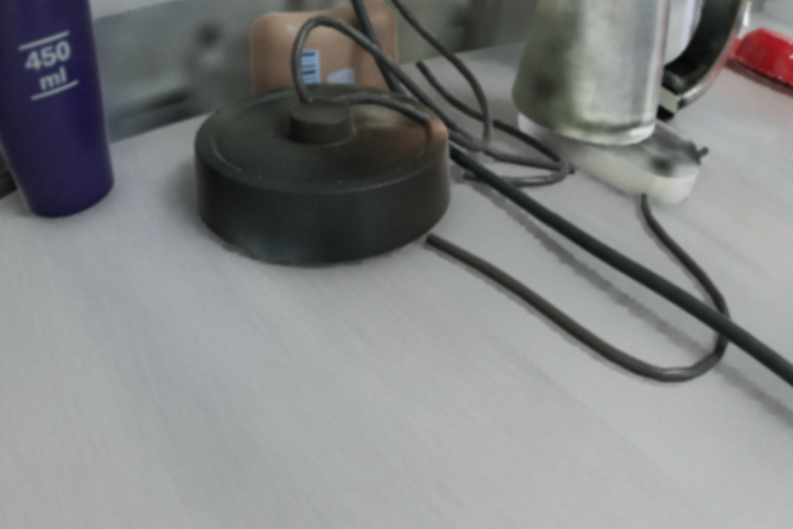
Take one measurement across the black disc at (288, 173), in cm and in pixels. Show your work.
Real size ≈ 13.4 cm
Edge pixels: (194, 173), (450, 173)
Apparent size = 450 - 194 = 256 px
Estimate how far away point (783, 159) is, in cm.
35.3
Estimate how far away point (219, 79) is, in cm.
40.2
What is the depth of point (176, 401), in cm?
19.0
